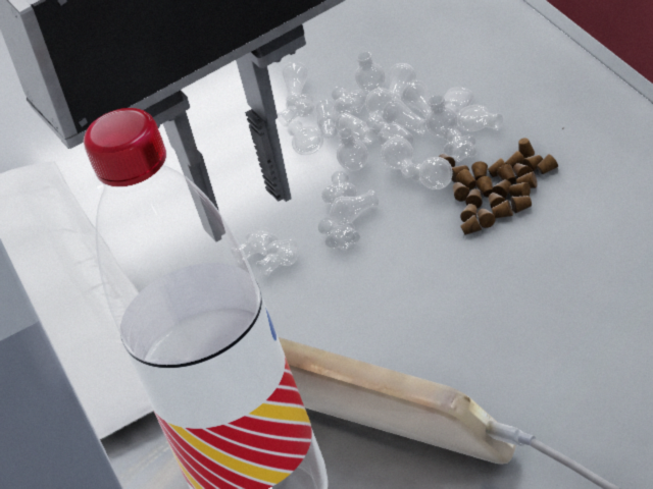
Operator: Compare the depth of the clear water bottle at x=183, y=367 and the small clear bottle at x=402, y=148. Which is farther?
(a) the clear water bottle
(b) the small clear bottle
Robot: b
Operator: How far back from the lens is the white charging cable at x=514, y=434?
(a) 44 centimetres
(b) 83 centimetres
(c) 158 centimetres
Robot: b
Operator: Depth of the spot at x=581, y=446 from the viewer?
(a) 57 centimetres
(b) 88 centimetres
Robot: b
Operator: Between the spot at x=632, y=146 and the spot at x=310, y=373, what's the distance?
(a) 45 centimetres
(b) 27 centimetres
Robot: b
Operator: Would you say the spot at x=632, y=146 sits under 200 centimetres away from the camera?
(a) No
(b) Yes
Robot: b
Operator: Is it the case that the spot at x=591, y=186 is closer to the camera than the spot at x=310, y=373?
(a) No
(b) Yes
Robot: a
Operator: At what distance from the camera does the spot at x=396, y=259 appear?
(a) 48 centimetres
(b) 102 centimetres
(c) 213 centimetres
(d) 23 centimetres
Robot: b
